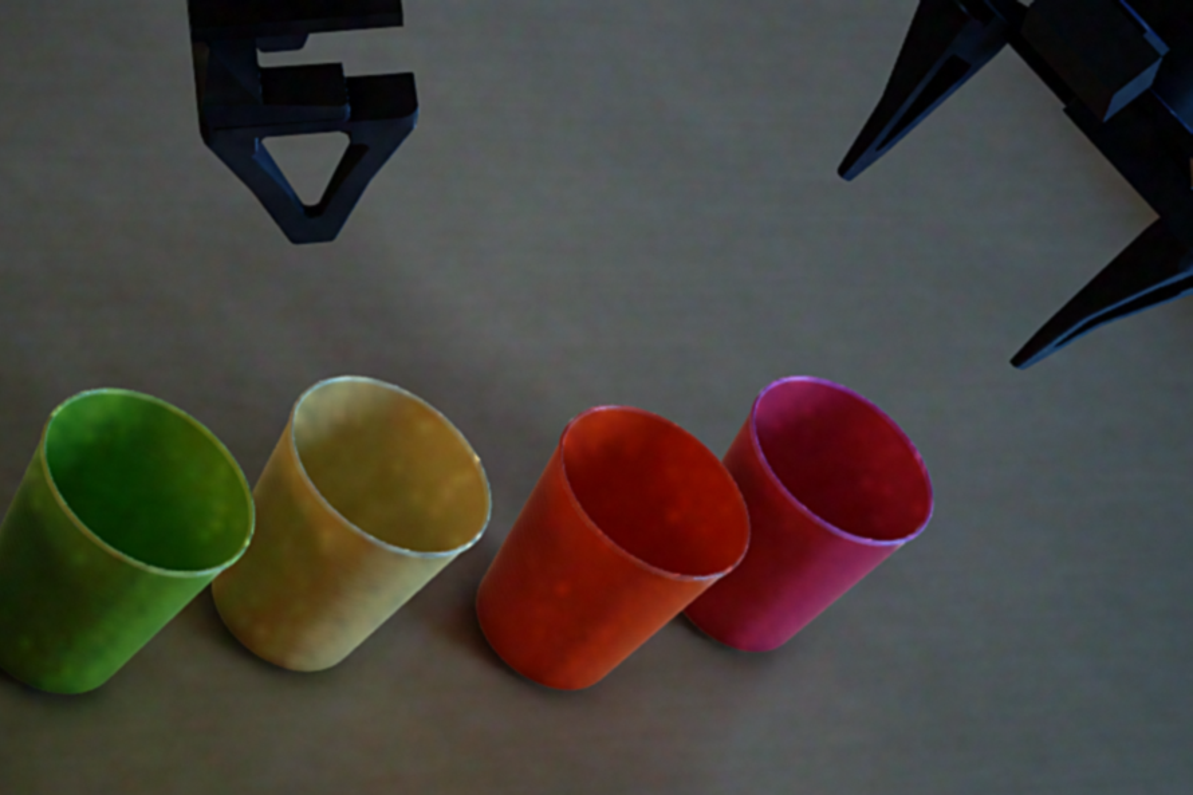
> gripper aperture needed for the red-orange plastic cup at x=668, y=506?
7 cm.
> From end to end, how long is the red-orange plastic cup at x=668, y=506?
10 cm.
